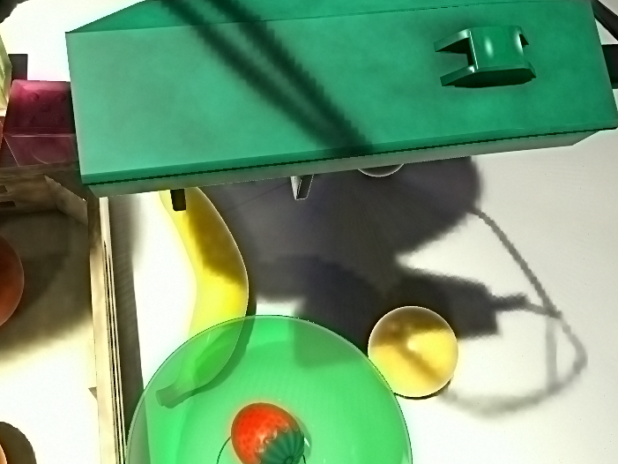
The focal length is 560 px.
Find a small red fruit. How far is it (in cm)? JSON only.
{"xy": [261, 425], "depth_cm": 33.7}
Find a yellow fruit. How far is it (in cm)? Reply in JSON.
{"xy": [408, 333], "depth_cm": 36.4}
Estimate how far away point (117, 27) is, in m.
0.12
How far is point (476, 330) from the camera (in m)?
0.43
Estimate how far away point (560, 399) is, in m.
0.41
